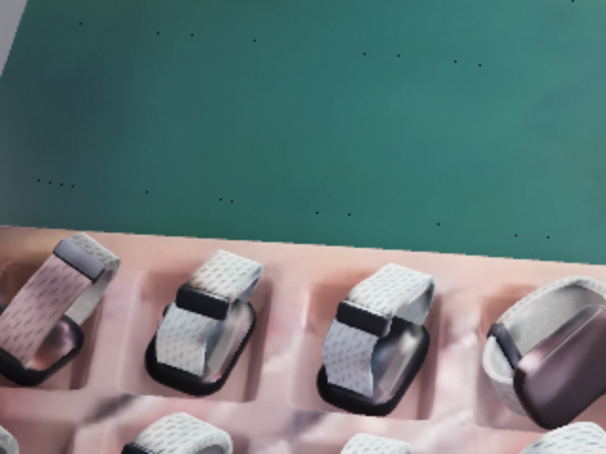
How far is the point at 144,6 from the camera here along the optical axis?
128.2 centimetres

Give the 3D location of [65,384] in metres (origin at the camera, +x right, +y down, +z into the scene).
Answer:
(-0.100, 0.066, 1.097)

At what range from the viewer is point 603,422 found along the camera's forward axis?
107.5cm

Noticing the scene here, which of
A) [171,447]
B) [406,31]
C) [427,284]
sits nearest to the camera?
[171,447]

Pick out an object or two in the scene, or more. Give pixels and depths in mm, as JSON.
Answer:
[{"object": "watch", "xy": [370, 349], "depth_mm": 1056}]

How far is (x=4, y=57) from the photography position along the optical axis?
4.101 feet

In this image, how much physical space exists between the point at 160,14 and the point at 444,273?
0.798ft

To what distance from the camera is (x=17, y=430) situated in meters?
1.062

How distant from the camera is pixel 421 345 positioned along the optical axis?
109.9 cm

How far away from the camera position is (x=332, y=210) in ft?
3.884

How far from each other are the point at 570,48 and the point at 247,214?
191 mm

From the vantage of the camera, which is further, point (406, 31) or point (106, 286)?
point (406, 31)

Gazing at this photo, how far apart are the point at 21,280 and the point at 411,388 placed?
0.574 ft

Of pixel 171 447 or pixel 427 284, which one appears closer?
pixel 171 447

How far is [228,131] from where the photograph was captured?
122.0 centimetres

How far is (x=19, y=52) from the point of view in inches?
49.55

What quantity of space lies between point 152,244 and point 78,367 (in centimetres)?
6.4

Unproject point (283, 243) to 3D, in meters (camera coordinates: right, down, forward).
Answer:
(-0.009, 0.007, 1.170)
